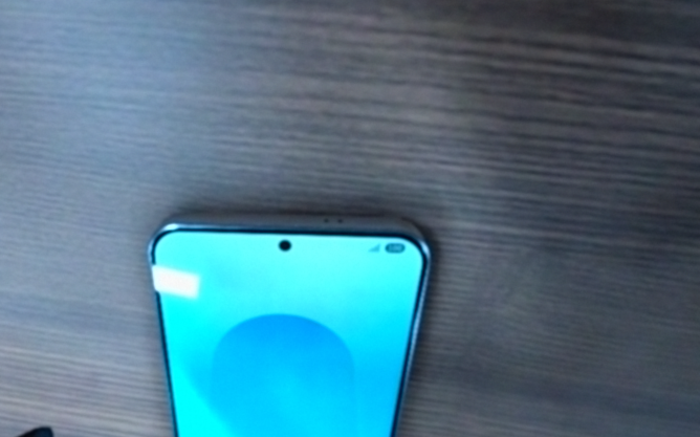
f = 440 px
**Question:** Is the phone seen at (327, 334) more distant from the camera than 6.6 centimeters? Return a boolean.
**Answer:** True

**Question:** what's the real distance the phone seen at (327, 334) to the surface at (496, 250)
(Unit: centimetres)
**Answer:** ~4.9 centimeters.

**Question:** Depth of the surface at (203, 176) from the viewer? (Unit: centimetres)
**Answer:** ~10.5 centimeters.

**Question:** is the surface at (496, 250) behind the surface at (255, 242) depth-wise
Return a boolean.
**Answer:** True

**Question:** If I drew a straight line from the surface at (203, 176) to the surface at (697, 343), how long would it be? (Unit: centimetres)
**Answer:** ~14.5 centimeters.

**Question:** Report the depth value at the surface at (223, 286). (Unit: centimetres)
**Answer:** ~10.9 centimeters.

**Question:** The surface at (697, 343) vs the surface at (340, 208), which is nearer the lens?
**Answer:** The surface at (340, 208).

